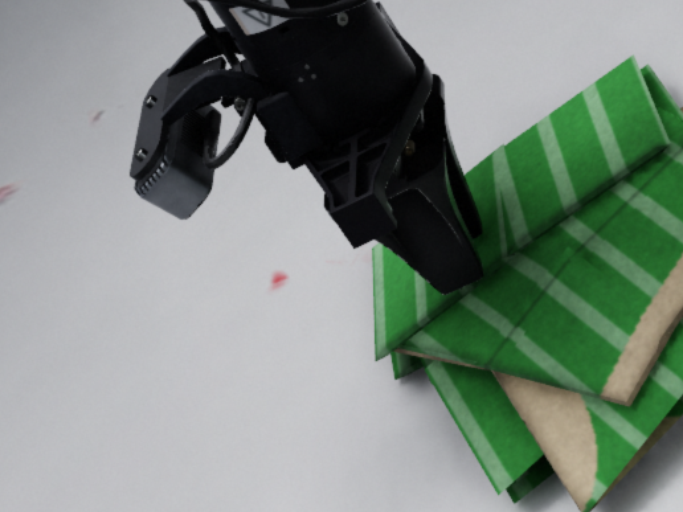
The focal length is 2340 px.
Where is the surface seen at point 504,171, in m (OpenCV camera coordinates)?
(0.074, -0.038, 1.058)

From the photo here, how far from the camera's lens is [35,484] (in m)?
1.17

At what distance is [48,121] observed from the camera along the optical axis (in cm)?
135.0

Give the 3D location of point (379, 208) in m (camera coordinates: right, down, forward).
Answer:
(0.015, -0.019, 0.917)

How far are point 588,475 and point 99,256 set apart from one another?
393mm

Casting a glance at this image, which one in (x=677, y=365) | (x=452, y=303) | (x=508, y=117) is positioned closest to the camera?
(x=677, y=365)

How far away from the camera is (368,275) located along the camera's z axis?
1.12m

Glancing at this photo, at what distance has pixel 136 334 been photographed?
3.916 ft

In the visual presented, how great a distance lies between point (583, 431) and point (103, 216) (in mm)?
400

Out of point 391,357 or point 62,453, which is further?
point 62,453

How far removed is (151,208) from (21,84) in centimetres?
18.3

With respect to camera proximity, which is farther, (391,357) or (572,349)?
(391,357)

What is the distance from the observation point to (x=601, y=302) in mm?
965

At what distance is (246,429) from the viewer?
1.10 metres

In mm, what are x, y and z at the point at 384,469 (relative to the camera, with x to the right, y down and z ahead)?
(19, 95, 1038)

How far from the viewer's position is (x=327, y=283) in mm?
1131

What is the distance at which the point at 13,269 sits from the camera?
1.29 metres

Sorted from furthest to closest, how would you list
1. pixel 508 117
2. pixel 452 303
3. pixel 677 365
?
pixel 508 117
pixel 452 303
pixel 677 365

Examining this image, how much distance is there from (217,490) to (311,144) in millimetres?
205

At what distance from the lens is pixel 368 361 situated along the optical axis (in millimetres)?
1083

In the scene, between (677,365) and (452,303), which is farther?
(452,303)

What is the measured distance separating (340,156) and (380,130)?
0.066ft

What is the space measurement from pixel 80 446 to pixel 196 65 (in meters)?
0.26
